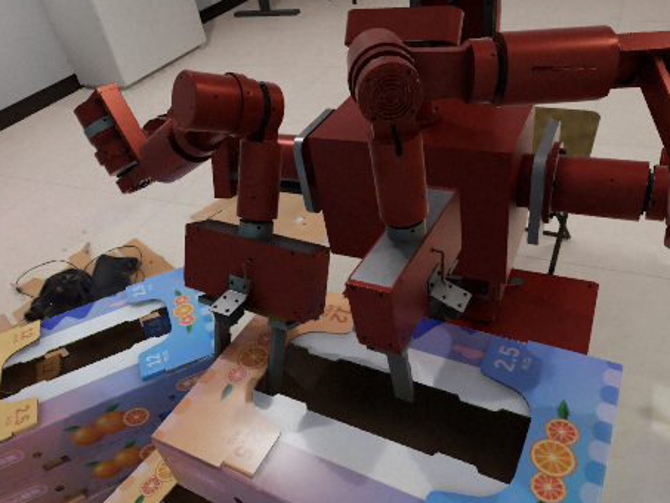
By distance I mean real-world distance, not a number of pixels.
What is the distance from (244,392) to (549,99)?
1.322 feet

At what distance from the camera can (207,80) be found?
48.7 centimetres

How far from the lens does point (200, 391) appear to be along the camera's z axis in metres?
0.583

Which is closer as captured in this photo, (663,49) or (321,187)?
(663,49)

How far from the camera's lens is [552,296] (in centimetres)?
123.2

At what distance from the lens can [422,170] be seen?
1.471 ft

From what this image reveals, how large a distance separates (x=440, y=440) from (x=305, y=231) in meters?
1.492

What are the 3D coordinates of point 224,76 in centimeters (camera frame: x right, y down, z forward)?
(-10.3, -16.2, 50.6)

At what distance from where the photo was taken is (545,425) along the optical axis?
1.597 feet

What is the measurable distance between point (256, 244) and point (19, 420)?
499mm

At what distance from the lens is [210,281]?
0.599 m

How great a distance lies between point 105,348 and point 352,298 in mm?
719

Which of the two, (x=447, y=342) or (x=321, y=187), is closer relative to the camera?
(x=447, y=342)

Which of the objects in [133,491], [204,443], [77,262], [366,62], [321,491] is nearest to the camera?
[366,62]

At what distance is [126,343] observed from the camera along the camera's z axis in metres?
1.014

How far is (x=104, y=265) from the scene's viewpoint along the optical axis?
6.326 ft

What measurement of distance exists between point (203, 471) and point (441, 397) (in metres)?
0.277

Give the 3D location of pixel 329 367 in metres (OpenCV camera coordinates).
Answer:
(-0.007, 0.149, 0.698)

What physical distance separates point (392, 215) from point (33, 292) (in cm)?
192.1

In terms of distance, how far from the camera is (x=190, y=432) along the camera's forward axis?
0.542 meters

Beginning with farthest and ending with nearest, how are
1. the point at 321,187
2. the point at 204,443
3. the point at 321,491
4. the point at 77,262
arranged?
the point at 77,262
the point at 321,187
the point at 204,443
the point at 321,491

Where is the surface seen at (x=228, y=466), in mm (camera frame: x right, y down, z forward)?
(-99, 199, 505)

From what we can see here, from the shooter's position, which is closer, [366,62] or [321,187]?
[366,62]
